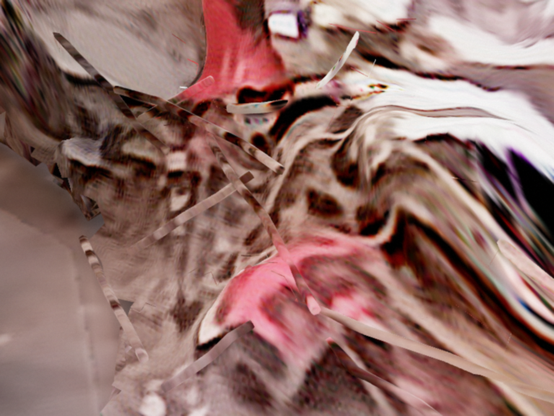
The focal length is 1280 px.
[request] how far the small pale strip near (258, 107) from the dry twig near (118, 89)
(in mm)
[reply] Around 97 millimeters, point to point.
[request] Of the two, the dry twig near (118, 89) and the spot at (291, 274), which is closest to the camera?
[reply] The spot at (291, 274) is nearer.
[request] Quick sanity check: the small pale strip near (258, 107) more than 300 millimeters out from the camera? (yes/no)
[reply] yes
